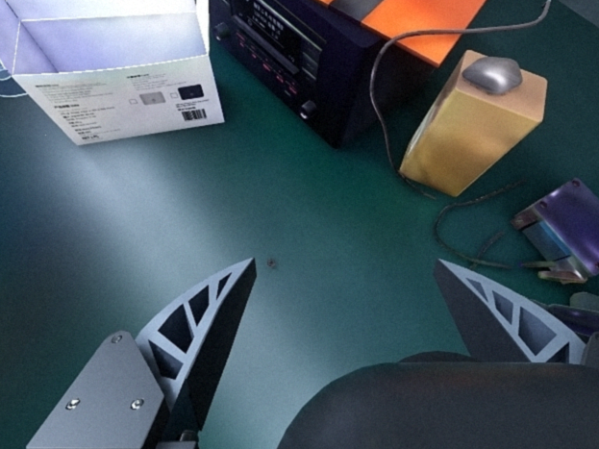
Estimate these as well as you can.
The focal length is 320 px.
the orange box at pixel (x=376, y=0) ↔ pixel (x=408, y=409) distance:
34.3 cm
camera depth of pixel (x=559, y=257):
34.0 cm
the orange box at pixel (x=376, y=0)-to-pixel (x=58, y=300) depth gap:
4.6 cm
